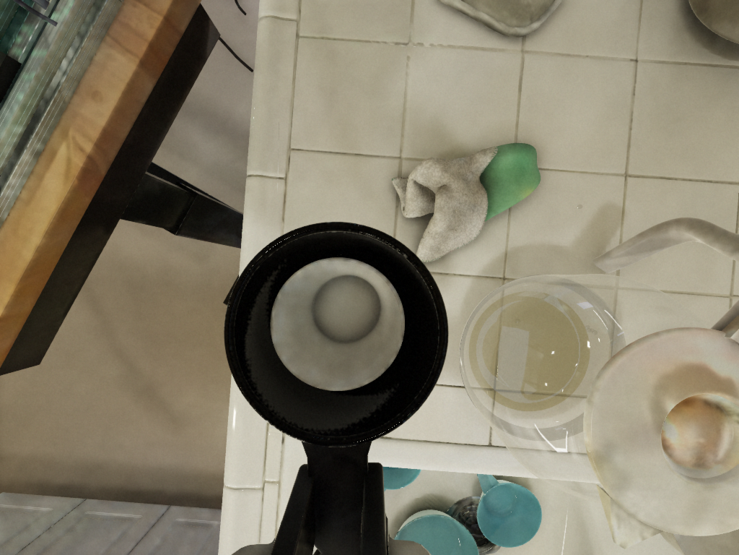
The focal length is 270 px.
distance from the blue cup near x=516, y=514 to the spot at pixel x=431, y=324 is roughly fifty-six centimetres
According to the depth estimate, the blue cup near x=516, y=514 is forty-six centimetres from the camera.
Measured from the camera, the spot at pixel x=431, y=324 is eleven centimetres away.
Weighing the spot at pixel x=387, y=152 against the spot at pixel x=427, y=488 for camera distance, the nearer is the spot at pixel x=387, y=152.
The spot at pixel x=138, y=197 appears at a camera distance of forty-five centimetres.
